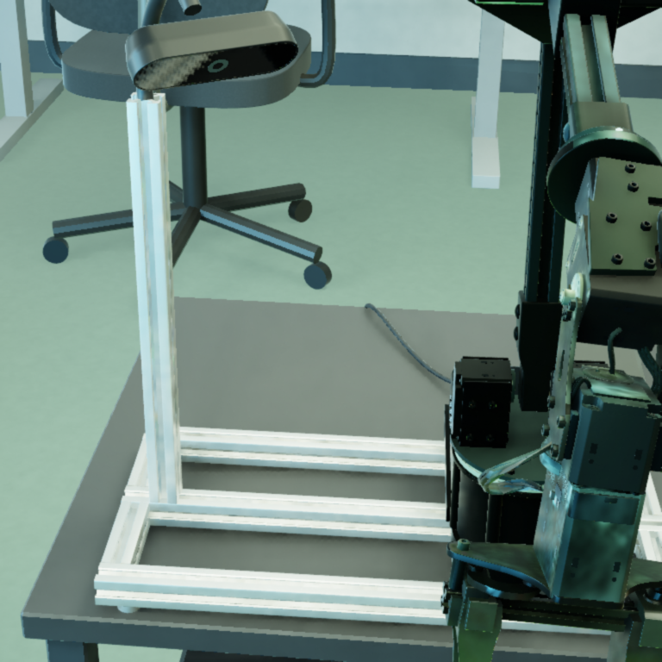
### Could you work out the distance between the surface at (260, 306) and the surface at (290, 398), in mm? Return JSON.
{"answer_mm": 173}

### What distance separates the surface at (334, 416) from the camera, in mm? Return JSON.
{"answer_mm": 1085}

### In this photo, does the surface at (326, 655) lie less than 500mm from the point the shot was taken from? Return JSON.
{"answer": false}

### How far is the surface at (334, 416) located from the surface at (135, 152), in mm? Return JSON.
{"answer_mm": 349}

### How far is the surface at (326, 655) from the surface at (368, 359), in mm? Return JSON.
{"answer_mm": 367}

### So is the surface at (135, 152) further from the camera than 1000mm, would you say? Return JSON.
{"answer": false}

